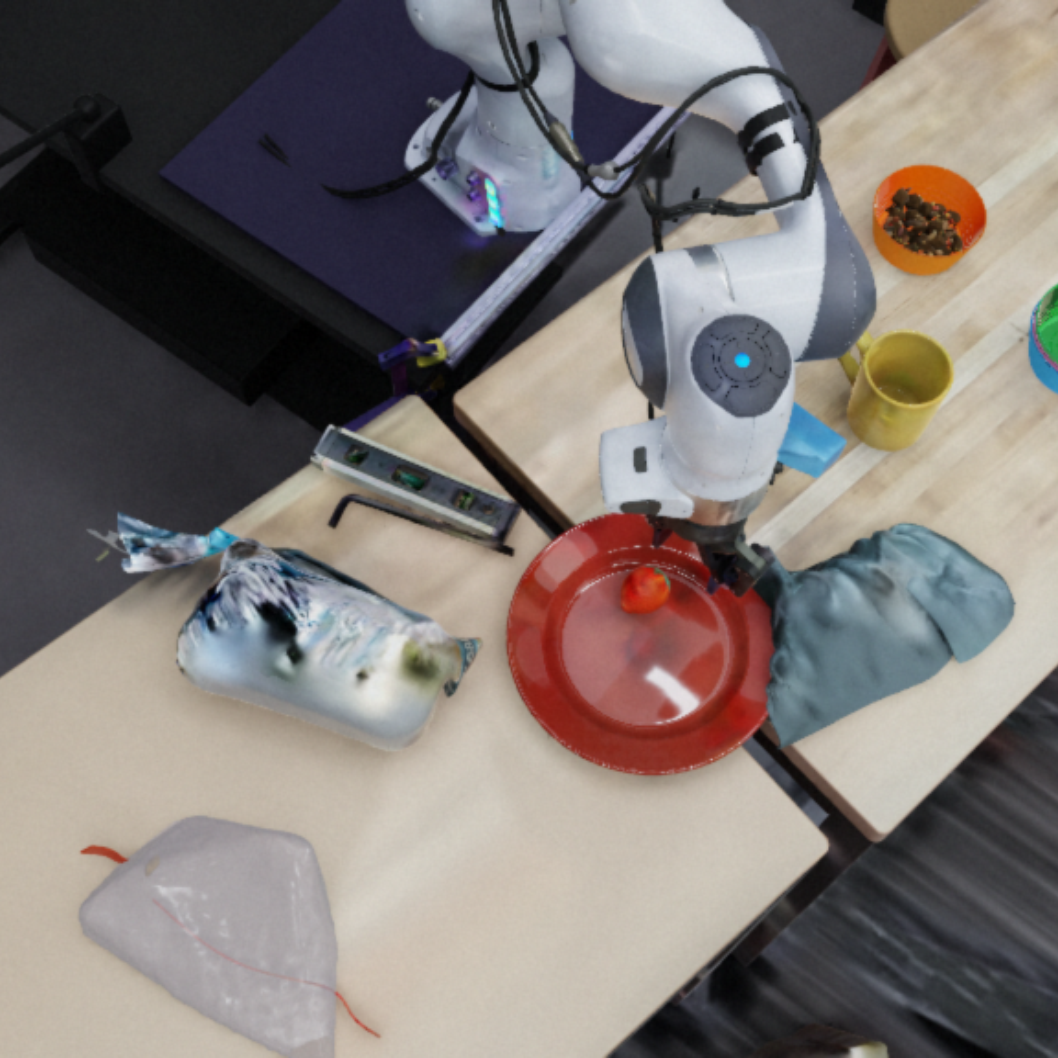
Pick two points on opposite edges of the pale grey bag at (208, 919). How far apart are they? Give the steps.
Actual size: about 19.8 cm
Opposite edges: (173, 821), (252, 1041)
Size in the image = sqrt((252 - 173)^2 + (1041 - 821)^2) = 234 px
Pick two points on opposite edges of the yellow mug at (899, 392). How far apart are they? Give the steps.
Actual size: about 11.9 cm
Opposite edges: (890, 330), (908, 446)
Size in the image = sqrt((908 - 890)^2 + (446 - 330)^2) = 117 px
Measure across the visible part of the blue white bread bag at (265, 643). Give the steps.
Actual size: about 15.3 cm
Opposite edges: (246, 703), (297, 549)
Size in the image = sqrt((297 - 246)^2 + (703 - 549)^2) = 162 px
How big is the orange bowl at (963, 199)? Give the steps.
Actual size: about 12.3 cm
Opposite edges: (872, 220), (986, 220)
Size in the image = 986 - 872 = 114 px
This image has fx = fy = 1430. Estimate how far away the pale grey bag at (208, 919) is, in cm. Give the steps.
Depth = focal length * actual size / size in the image = 1430 * 19.8 / 234 = 121.0 cm
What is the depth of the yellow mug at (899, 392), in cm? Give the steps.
Depth = focal length * actual size / size in the image = 1430 * 11.9 / 117 = 145.4 cm
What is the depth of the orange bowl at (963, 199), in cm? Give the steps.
Depth = focal length * actual size / size in the image = 1430 * 12.3 / 114 = 154.3 cm
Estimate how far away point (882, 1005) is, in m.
2.13
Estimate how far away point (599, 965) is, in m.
1.21
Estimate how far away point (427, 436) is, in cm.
141.3
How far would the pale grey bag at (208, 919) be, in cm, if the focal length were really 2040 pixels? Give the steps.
Depth = focal length * actual size / size in the image = 2040 * 19.8 / 234 = 172.6 cm
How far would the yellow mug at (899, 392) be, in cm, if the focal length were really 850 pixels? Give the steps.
Depth = focal length * actual size / size in the image = 850 * 11.9 / 117 = 86.5 cm
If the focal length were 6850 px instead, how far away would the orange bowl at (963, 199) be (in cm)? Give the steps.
Depth = focal length * actual size / size in the image = 6850 * 12.3 / 114 = 739.1 cm
